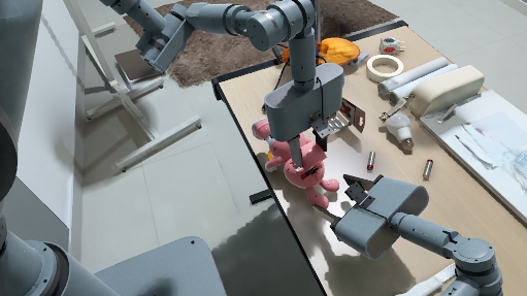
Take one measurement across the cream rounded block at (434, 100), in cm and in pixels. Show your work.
Physical size ≈ 10.8 cm
Endpoints: (420, 82), (446, 116)
Apparent size = sqrt((446 - 420)^2 + (116 - 82)^2) = 43 px
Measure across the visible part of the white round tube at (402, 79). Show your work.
Physical size ≈ 22.1 cm
Endpoints: (378, 90), (447, 61)
Apparent size = sqrt((447 - 378)^2 + (90 - 61)^2) = 75 px
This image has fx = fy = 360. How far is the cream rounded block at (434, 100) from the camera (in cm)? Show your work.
Depth = focal length * physical size / apparent size = 360 * 10.8 / 43 = 90.4 cm
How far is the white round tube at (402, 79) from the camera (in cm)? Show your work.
Depth = focal length * physical size / apparent size = 360 * 22.1 / 75 = 106.1 cm
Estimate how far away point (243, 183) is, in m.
1.782
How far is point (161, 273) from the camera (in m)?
1.160
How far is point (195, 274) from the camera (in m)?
1.149
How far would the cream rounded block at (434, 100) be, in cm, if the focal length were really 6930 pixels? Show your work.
Depth = focal length * physical size / apparent size = 6930 * 10.8 / 43 = 1740.6 cm
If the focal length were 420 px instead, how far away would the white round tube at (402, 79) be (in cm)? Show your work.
Depth = focal length * physical size / apparent size = 420 * 22.1 / 75 = 123.8 cm
